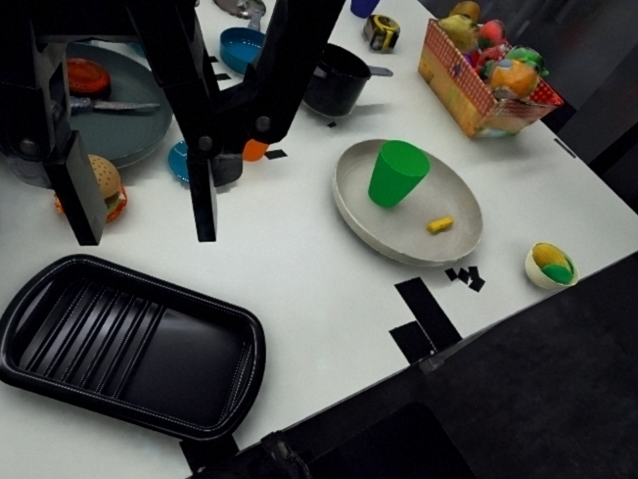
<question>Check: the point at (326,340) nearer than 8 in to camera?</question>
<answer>Nope.</answer>
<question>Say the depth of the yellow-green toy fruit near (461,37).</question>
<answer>37.2 in.</answer>
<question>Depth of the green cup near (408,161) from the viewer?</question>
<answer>26.9 in.</answer>
